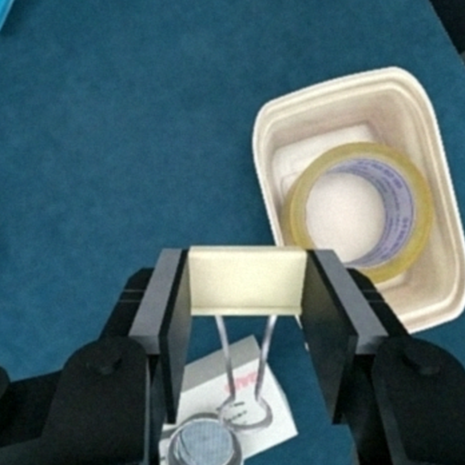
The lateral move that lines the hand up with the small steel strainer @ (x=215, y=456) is 1.2cm to the left.
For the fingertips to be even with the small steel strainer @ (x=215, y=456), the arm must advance 7.7cm.
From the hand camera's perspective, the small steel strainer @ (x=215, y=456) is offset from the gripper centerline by 18.3cm down.
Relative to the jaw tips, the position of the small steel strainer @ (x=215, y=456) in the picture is lower.
